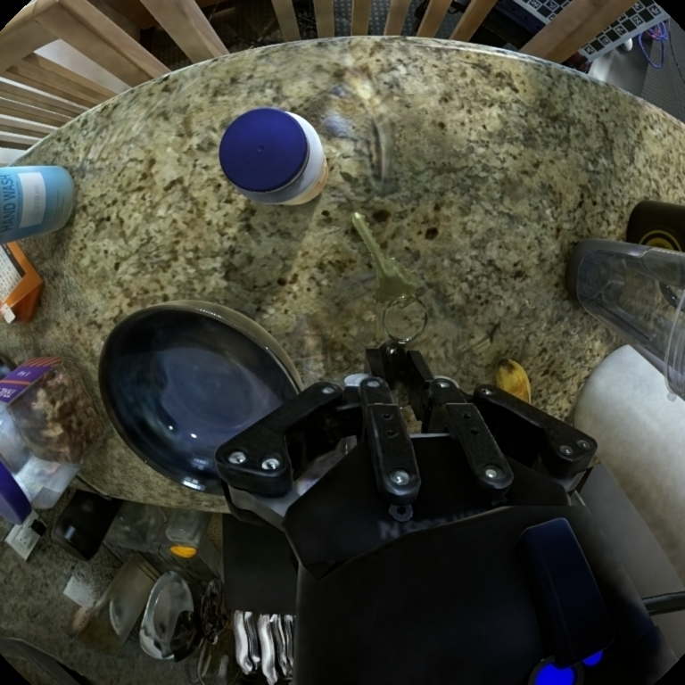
I need the actual distance from the keys @ (386, 292) to the knife @ (241, 657), not the on-screen one. [centimeters] 52.6 cm.
Estimate the camera's range to the knife @ (241, 657). [centimeters] 28.3 cm.
Answer this for the image: point (403, 380) closer to the camera than point (469, 225)? Yes.
Who's farther from the camera here, point (506, 227) or the keys @ (386, 292)? Point (506, 227).
how far is it point (506, 227) to point (271, 419)
[centimeters] 23.3 cm.
Point (271, 419) vs point (341, 4), which is nearer the lens? Point (271, 419).
What's the 3D distance point (676, 472) to point (433, 651) (centimeters)? 30.3 cm.
